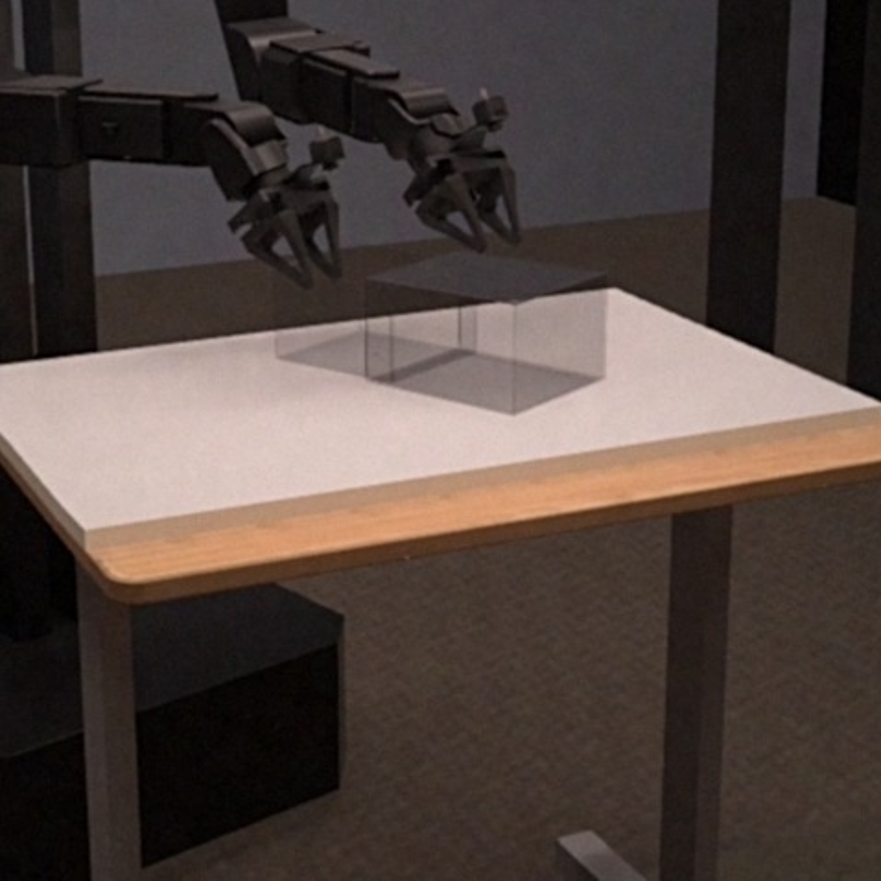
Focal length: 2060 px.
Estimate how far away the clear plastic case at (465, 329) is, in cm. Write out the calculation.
Real size ≈ 24.2 cm
Edges: (364, 314), (605, 350)
Size in pixels = √((605 - 364)² + (350 - 314)²) = 244 px
Distance from the camera = focal length × real size / size in pixels = 2060 × 24.2 / 244 = 204.3 cm
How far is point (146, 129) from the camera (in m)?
2.147
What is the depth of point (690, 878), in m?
2.272
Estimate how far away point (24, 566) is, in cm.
261.9
